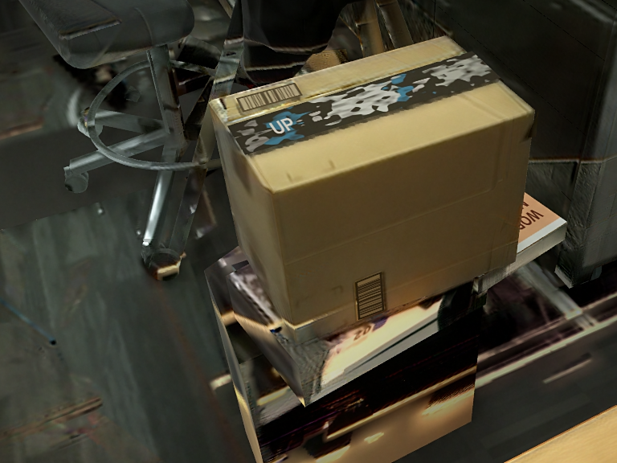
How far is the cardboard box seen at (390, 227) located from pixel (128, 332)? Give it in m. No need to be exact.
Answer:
1.0
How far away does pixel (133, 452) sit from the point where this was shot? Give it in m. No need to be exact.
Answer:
1.5
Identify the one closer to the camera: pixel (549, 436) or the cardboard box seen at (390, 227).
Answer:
cardboard box seen at (390, 227)
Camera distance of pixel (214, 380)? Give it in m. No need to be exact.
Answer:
1.6
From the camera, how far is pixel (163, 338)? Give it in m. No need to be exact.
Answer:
1.7
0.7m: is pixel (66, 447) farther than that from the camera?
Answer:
Yep.
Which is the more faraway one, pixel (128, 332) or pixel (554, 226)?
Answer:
pixel (128, 332)
